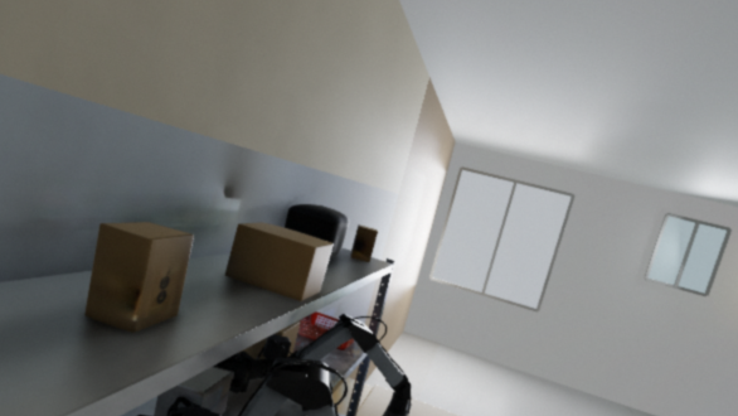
Check whether the width of the long carton @ (287,270) is under 0.1 metres.
=> no
Let me check the distance from the brown cardboard box @ (139,269) to the long carton @ (287,270). (Unit: m) No need to be exact.
=> about 0.41 metres
How far into the scene is the brown cardboard box @ (139,269), counting from the camera? (Unit: m) No need to be exact.
=> about 0.61 metres
